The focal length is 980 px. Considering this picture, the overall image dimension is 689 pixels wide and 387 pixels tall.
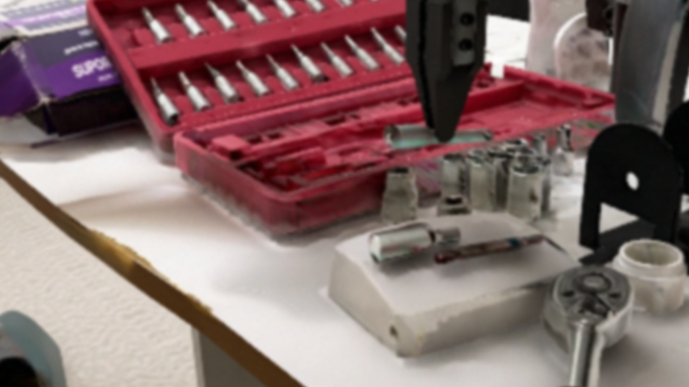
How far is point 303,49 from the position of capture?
0.650m

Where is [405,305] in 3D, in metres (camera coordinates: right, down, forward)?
(0.022, 0.041, 0.357)

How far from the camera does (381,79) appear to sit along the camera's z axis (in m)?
0.629

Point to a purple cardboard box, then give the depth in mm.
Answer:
[53, 86], 578 mm

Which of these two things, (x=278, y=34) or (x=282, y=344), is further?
(x=278, y=34)

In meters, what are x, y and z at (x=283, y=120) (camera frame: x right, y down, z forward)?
(-0.036, -0.043, 0.578)

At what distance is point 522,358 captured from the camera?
35.7 centimetres

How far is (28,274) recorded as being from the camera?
159.9 cm

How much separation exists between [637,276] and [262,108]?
27.2cm

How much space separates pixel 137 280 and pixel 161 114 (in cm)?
15.8

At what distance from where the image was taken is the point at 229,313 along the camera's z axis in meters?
0.395

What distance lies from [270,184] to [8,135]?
21.7 centimetres

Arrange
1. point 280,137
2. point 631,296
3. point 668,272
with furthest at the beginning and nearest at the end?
point 280,137 → point 668,272 → point 631,296

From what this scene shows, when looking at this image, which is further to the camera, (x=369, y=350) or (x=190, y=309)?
(x=190, y=309)

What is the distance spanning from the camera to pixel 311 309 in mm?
396

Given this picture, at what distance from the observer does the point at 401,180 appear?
463mm

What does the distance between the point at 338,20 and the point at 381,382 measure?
364 millimetres

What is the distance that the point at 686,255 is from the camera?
0.424m
